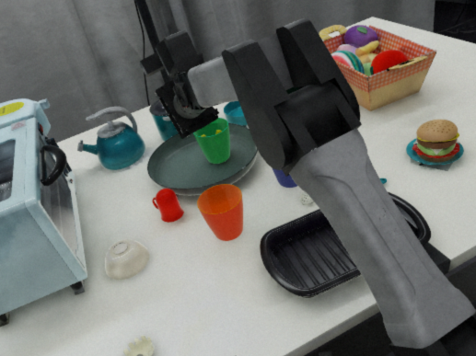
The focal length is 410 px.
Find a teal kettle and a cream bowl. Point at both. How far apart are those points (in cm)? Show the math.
Teal kettle: at (121, 143), depth ≈ 96.0 cm
Cream bowl: at (117, 257), depth ≈ 70.2 cm
Offset across the image ≈ 24.5 cm
Depth offset = 96.0 - 70.2 = 25.8 cm
Straight-line distance = √(offset across the image² + depth offset²) = √(24.5² + 25.8²) = 35.6 cm
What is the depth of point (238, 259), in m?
0.69
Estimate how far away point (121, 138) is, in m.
0.96
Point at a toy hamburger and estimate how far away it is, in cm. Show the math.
Pixel: (436, 135)
Edges: (436, 119), (436, 162)
Size in the image = 162 - 119 = 43 px
True size ≈ 7.9 cm
Distance = focal length · true size / size in the image = 410 · 7.9 / 43 = 75.3 cm
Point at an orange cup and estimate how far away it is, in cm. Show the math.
Pixel: (216, 206)
Edges: (220, 185), (220, 238)
Size in the image = 238 - 185 = 53 px
True size ≈ 9.5 cm
Distance = focal length · true size / size in the image = 410 · 9.5 / 53 = 73.5 cm
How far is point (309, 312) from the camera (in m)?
0.58
